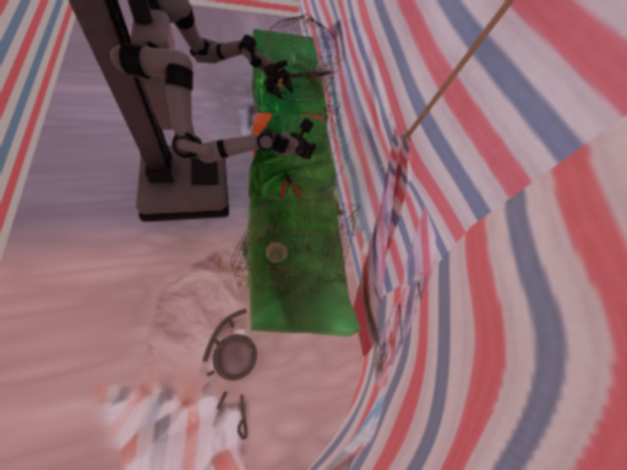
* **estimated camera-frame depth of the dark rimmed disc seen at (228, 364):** 133.3 cm
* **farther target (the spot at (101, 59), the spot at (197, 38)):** the spot at (197, 38)
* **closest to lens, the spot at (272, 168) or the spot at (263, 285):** the spot at (263, 285)
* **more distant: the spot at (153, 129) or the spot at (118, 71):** the spot at (153, 129)
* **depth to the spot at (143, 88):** 110.1 cm
